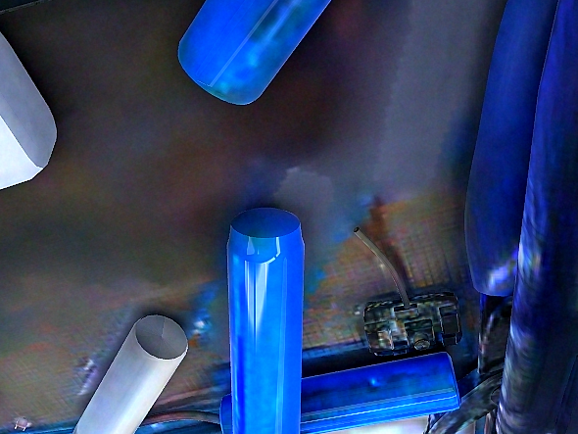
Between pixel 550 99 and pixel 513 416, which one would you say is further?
pixel 513 416

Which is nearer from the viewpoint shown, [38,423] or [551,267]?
[551,267]

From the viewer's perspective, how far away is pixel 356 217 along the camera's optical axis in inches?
5.37

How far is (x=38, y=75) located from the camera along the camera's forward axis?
11.7 cm

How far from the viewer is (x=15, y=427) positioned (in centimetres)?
17.3

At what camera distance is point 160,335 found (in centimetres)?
14.7

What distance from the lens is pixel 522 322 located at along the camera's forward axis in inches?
4.93

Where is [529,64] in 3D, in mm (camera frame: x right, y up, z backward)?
(36, 23, -107)

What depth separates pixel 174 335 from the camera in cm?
14.9

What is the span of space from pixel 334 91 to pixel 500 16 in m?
0.029

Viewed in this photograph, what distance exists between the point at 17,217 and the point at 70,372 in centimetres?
4.5

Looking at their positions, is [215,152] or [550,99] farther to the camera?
[215,152]

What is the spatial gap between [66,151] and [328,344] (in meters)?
0.070

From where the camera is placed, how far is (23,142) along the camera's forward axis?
0.350 ft

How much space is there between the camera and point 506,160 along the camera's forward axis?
0.387ft

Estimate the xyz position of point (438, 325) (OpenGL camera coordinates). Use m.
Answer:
(0.032, -0.023, -0.153)
